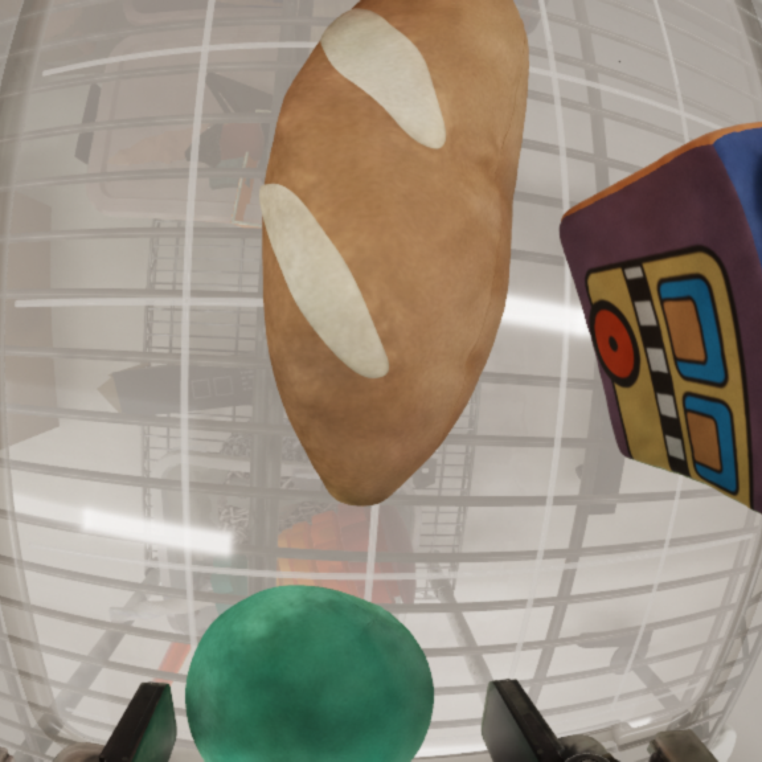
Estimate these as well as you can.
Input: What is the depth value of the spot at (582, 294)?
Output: ~12.7 cm
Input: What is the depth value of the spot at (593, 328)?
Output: ~12.8 cm
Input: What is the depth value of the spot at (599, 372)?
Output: ~13.3 cm
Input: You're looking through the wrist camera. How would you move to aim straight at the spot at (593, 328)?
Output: Right by 7.9 cm / up by 10.4 cm
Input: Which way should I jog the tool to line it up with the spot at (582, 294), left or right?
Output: Right
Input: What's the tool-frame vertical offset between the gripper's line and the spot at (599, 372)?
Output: Up by 9.1 cm
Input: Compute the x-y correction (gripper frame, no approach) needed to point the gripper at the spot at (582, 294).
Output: Right by 7.5 cm / up by 11.4 cm
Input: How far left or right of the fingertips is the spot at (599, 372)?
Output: Right by 8.4 cm
